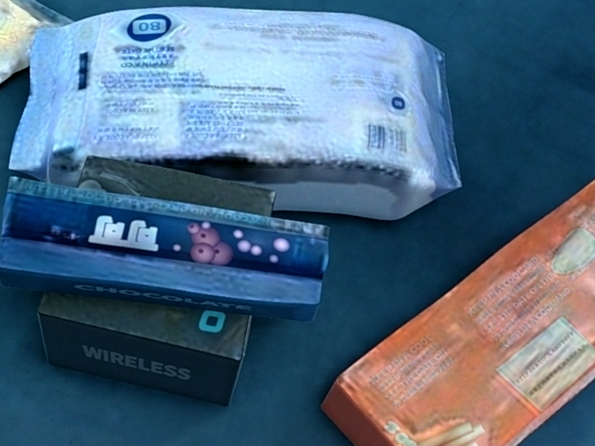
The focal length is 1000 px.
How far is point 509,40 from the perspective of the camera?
0.725m

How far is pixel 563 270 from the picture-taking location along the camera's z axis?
0.584 meters

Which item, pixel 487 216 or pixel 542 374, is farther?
pixel 487 216

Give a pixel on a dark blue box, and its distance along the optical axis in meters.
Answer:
(44,247), 0.487 meters

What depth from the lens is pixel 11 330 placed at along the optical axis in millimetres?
569

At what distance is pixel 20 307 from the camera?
1.891 ft

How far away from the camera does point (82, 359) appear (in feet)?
1.780

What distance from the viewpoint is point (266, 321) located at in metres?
0.596

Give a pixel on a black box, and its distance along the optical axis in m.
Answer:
(83, 332), 0.506 m

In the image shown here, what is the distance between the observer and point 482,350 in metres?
0.552

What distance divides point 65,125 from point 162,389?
0.158m

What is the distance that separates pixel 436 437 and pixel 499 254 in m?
0.118

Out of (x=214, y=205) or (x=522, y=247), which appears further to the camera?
(x=522, y=247)

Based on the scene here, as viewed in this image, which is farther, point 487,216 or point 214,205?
point 487,216

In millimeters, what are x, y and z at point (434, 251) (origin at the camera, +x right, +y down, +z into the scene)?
(86, 18, 635)

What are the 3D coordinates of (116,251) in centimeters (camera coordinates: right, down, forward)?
(-9.0, 1.4, 49.2)

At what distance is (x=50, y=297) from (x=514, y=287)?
25.9 centimetres

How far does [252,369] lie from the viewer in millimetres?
581

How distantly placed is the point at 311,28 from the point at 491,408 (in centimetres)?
24.4

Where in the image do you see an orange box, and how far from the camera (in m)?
(461, 369), 0.545 m
